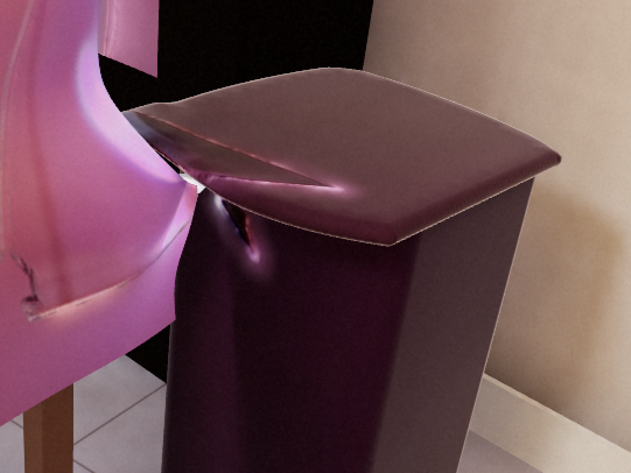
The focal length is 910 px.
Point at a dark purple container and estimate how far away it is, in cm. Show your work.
Pixel: (414, 147)
Edges: (149, 104), (501, 192)
Apparent size = √((501 - 149)² + (192 - 104)²) = 363 px
True size ≈ 30.8 cm
Distance = focal length × true size / apparent size = 910 × 30.8 / 363 = 77.2 cm
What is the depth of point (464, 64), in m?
1.117
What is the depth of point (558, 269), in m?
1.118
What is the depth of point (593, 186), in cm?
105.7
